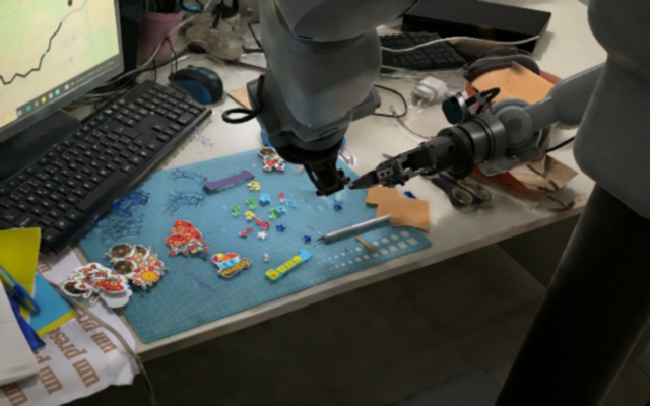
How far is the black keyboard at pixel <47, 198> from me, looking through this camera in millimeters? Leave out the unit.
Answer: 1132
How far is the floral cutout at pixel <116, 255> from me, looking through this camera in millimeters? Leave out the unit.
Answer: 1095
How far is the tan sheet at pixel <409, 212> from me, looking through this camera in millimeters? Leave out the unit.
Answer: 1287
How far is the black handled scissors at pixel <448, 185> from me, looking through this camera in millimeters? Leave out the unit.
Answer: 1356
How far is the teal cutting mat at pixel <200, 293> from me, looking through this camera in millimeters? Leave out the unit.
Answer: 1074
How far is the point at <537, 348> from me, looking through this camera in millimeters? Leave out the unit.
Answer: 1147
